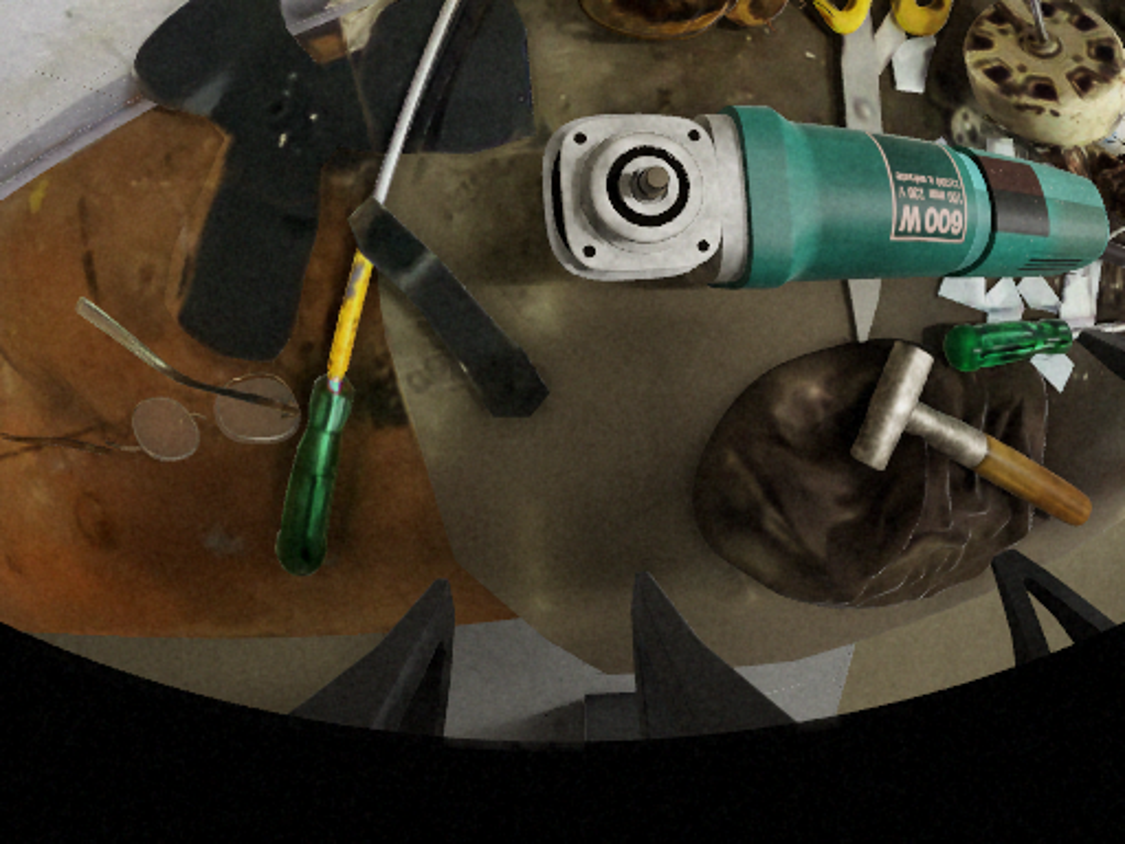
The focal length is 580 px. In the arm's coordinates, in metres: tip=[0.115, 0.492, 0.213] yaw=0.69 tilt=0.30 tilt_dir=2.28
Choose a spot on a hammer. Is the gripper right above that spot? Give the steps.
Hammer: at (890, 412)
Going straight down, the gripper lands at: (554, 428)
Error right in the image ≈ 0.160 m
Error up in the image ≈ 0.018 m
Image right, in the arm's axes = (cos(yaw), sin(yaw)) = (cos(0.69), sin(0.69)) = (0.771, 0.637)
Image up, in the arm's axes = (-sin(yaw), cos(yaw)) = (-0.637, 0.771)
Move = error right · image right + error up · image up = 0.160 · (0.771, 0.637) + 0.018 · (-0.637, 0.771) = (0.112, 0.116) m
Goal = tip + move = (0.115, 0.492) + (0.112, 0.116) = (0.227, 0.608) m
Length of the move = √(0.112² + 0.116²) = 0.161 m
Lined up (within 0.02 m)? 0.161 ≥ 0.02, so no
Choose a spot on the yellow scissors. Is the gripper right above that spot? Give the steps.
Yellow scissors: at (871, 49)
Going straight down, the gripper lands at: (554, 428)
Error right in the image ≈ 0.169 m
Error up in the image ≈ 0.209 m
Image right, in the arm's axes = (cos(yaw), sin(yaw)) = (cos(0.69), sin(0.69)) = (0.771, 0.637)
Image up, in the arm's axes = (-sin(yaw), cos(yaw)) = (-0.637, 0.771)
Move = error right · image right + error up · image up = 0.169 · (0.771, 0.637) + 0.209 · (-0.637, 0.771) = (-0.003, 0.269) m
Goal = tip + move = (0.115, 0.492) + (-0.003, 0.269) = (0.112, 0.761) m
Length of the move = √((-0.003)² + 0.269²) = 0.269 m
Lined up (within 0.02 m)? 0.269 ≥ 0.02, so no
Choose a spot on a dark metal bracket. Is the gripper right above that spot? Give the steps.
Dark metal bracket: at (401, 260)
Going straight down, the gripper lands at: (554, 428)
Error right in the image ≈ -0.069 m
Error up in the image ≈ 0.084 m
Image right, in the arm's axes = (cos(yaw), sin(yaw)) = (cos(0.69), sin(0.69)) = (0.771, 0.637)
Image up, in the arm's axes = (-sin(yaw), cos(yaw)) = (-0.637, 0.771)
Move = error right · image right + error up · image up = -0.069 · (0.771, 0.637) + 0.084 · (-0.637, 0.771) = (-0.107, 0.021) m
Goal = tip + move = (0.115, 0.492) + (-0.107, 0.021) = (0.008, 0.513) m
Length of the move = √((-0.107)² + 0.021²) = 0.109 m
Lined up (within 0.02 m)? 0.109 ≥ 0.02, so no
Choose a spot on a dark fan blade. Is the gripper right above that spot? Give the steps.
Dark fan blade: at (220, 260)
Going straight down, the gripper lands at: (554, 428)
Error right in the image ≈ -0.176 m
Error up in the image ≈ 0.093 m
Image right, in the arm's axes = (cos(yaw), sin(yaw)) = (cos(0.69), sin(0.69)) = (0.771, 0.637)
Image up, in the arm's axes = (-sin(yaw), cos(yaw)) = (-0.637, 0.771)
Move = error right · image right + error up · image up = -0.176 · (0.771, 0.637) + 0.093 · (-0.637, 0.771) = (-0.195, -0.040) m
Goal = tip + move = (0.115, 0.492) + (-0.195, -0.040) = (-0.080, 0.452) m
Length of the move = √((-0.195)² + (-0.040)²) = 0.199 m
Lined up (within 0.02 m)? 0.199 ≥ 0.02, so no
